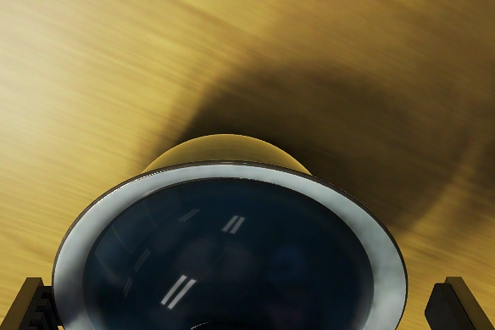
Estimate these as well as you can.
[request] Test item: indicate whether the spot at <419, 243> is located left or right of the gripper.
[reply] right
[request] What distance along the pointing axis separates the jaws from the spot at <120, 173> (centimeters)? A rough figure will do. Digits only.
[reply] 5
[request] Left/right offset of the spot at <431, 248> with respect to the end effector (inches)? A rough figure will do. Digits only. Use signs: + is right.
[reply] 3
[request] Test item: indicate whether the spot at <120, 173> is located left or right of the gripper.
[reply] left
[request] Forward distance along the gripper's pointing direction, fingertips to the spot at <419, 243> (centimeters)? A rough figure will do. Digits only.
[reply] 5
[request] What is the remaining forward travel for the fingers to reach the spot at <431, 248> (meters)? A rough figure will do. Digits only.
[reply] 0.05
